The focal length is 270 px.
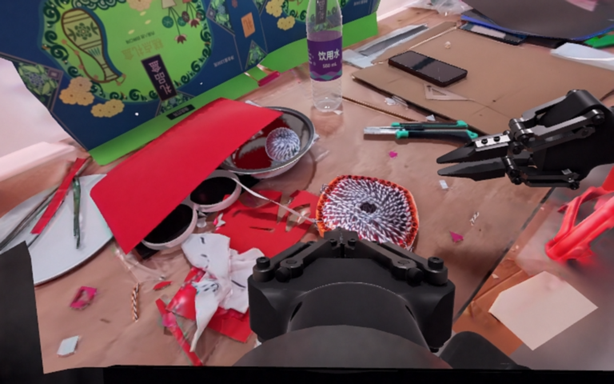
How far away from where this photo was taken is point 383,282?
123 mm

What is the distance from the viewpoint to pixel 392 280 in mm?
124

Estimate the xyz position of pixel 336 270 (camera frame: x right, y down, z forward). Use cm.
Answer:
(1.5, 3.8, 13.4)

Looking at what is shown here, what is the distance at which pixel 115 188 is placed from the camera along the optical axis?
430 mm

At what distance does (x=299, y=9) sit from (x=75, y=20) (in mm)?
462

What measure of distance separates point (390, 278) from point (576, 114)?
225mm

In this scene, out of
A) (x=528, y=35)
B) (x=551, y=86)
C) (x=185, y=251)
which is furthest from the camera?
(x=528, y=35)

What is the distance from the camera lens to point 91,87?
0.471 meters

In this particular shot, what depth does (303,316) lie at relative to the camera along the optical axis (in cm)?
8.9

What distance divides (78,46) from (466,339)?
1.032m

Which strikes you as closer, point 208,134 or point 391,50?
point 208,134

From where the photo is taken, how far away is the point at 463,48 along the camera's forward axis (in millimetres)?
681

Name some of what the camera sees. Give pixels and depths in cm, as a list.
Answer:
- red card sheet (168, 175): 40.5 cm
- crumpled white tissue (231, 267): 32.2 cm
- white round plate (50, 259): 35.5 cm
- clear water bottle (324, 26): 44.1 cm

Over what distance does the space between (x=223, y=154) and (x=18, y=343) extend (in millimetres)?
408

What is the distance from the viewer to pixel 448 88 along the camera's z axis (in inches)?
21.83

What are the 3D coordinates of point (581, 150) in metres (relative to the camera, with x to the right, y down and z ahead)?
(0.241, -0.037, 0.241)

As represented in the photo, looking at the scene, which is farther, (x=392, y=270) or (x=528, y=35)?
(x=528, y=35)

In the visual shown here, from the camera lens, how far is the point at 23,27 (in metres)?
0.380
